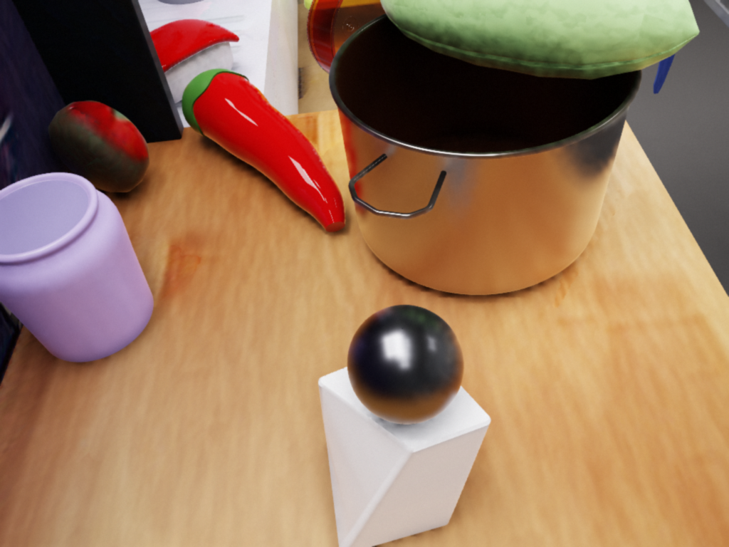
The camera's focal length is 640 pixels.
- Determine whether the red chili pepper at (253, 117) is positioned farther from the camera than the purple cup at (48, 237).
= yep
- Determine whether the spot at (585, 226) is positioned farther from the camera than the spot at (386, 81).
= nope
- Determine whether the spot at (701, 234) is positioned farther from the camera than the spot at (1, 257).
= yep
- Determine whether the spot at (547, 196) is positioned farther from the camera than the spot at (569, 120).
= nope
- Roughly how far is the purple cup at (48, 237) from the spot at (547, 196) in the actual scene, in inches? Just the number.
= 5.9
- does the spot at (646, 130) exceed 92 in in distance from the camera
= nope
